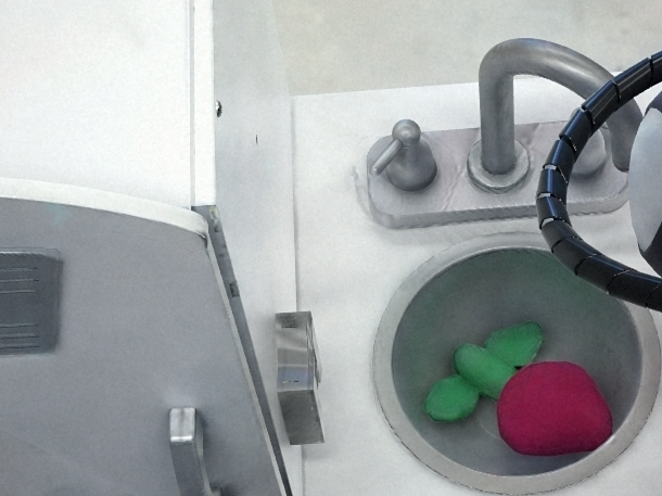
point-to-point distance the toy faucet located at (494,116)–the faucet handle located at (418,168):
0.2 ft
camera depth of the pink toy located at (546,422):
4.1 ft
the faucet handle located at (418,168) distance to camera:
4.1 ft
estimated depth of the toy faucet located at (494,116):
4.0 ft
